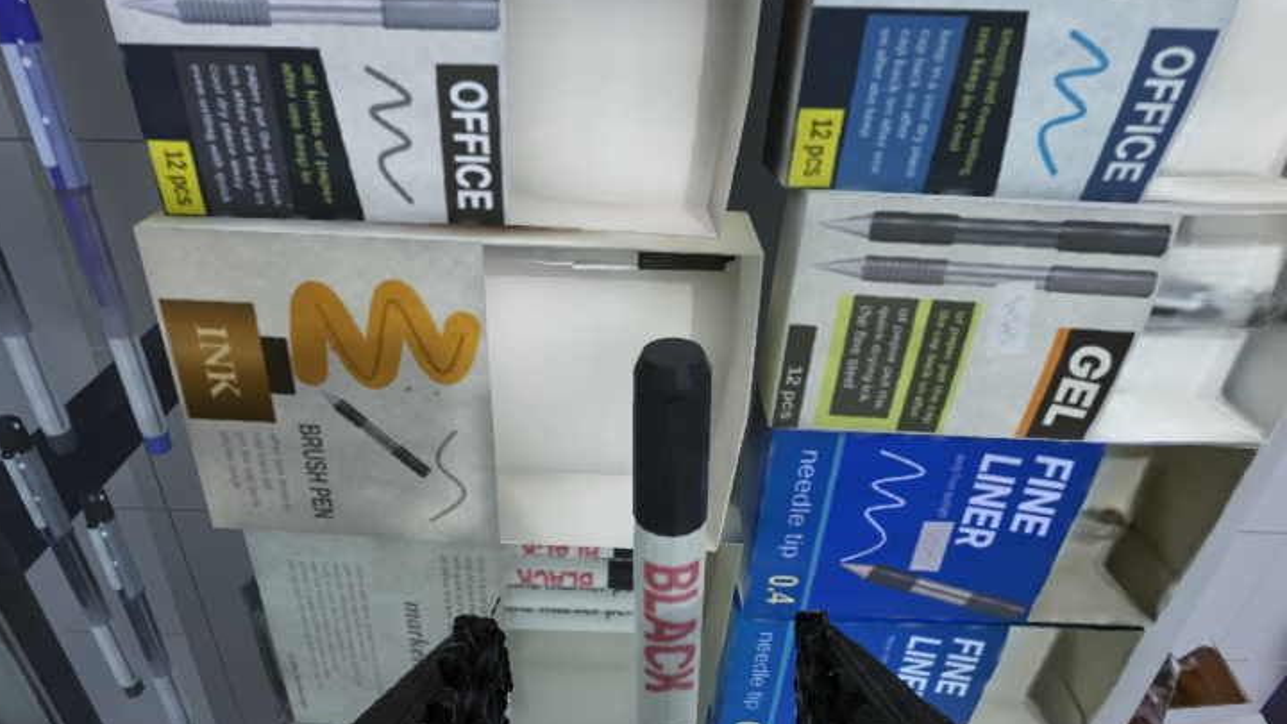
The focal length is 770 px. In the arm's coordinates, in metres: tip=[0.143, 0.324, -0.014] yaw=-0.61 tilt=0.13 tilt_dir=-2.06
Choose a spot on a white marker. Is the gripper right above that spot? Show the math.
White marker: at (658, 719)
Where the gripper would land: (643, 579)
Gap right in the image ≈ 0.003 m
Gap up in the image ≈ -0.030 m
Image right, in the arm's axes = (cos(yaw), sin(yaw)) = (cos(-0.61), sin(-0.61)) = (0.820, -0.573)
Image up, in the arm's axes = (-sin(yaw), cos(yaw)) = (0.573, 0.820)
Move = gap right × image right + gap up × image up = 0.003 × (0.820, -0.573) + (-0.030) × (0.573, 0.820) = (-0.015, -0.026) m
Goal = tip + move = (0.143, 0.324) + (-0.015, -0.026) = (0.128, 0.298) m
Distance to move = √((-0.015)² + (-0.026)²) = 0.030 m
Lined up (within 0.02 m)? 0.030 ≥ 0.02, so no
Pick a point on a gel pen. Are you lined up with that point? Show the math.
Gel pen: at (38, 372)
Where the gripper would land: (643, 579)
Gap right in the image ≈ -0.186 m
Gap up in the image ≈ -0.038 m (as if seen from straight overhead; perspective puts the point's pixel above the landing spot)
Image right, in the arm's axes = (cos(yaw), sin(yaw)) = (cos(-0.61), sin(-0.61)) = (0.820, -0.573)
Image up, in the arm's axes = (-sin(yaw), cos(yaw)) = (0.573, 0.820)
Move = gap right × image right + gap up × image up = -0.186 × (0.820, -0.573) + (-0.038) × (0.573, 0.820) = (-0.174, 0.075) m
Goal = tip + move = (0.143, 0.324) + (-0.174, 0.075) = (-0.031, 0.399) m
Distance to move = √((-0.174)² + 0.075²) = 0.189 m
Lined up (within 0.02 m)? 0.189 ≥ 0.02, so no
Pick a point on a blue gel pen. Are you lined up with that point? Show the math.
Blue gel pen: at (124, 340)
Where the gripper would land: (643, 579)
Gap right in the image ≈ -0.153 m
Gap up in the image ≈ -0.027 m (as if seen from straight overhead; perspective puts the point's pixel above the landing spot)
Image right, in the arm's axes = (cos(yaw), sin(yaw)) = (cos(-0.61), sin(-0.61)) = (0.820, -0.573)
Image up, in the arm's axes = (-sin(yaw), cos(yaw)) = (0.573, 0.820)
Move = gap right × image right + gap up × image up = -0.153 × (0.820, -0.573) + (-0.027) × (0.573, 0.820) = (-0.141, 0.066) m
Goal = tip + move = (0.143, 0.324) + (-0.141, 0.066) = (0.002, 0.390) m
Distance to move = √((-0.141)² + 0.066²) = 0.156 m
Lined up (within 0.02 m)? 0.156 ≥ 0.02, so no
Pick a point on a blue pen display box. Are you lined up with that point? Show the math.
Blue pen display box: at (989, 547)
Where the gripper would land: (643, 579)
Gap right in the image ≈ 0.113 m
Gap up in the image ≈ -0.095 m (as if seen from straight overhead; perspective puts the point's pixel above the landing spot)
Image right, in the arm's axes = (cos(yaw), sin(yaw)) = (cos(-0.61), sin(-0.61)) = (0.820, -0.573)
Image up, in the arm's axes = (-sin(yaw), cos(yaw)) = (0.573, 0.820)
Move = gap right × image right + gap up × image up = 0.113 × (0.820, -0.573) + (-0.095) × (0.573, 0.820) = (0.038, -0.143) m
Goal = tip + move = (0.143, 0.324) + (0.038, -0.143) = (0.181, 0.181) m
Distance to move = √(0.038² + (-0.143)²) = 0.148 m
Lined up (within 0.02 m)? 0.148 ≥ 0.02, so no
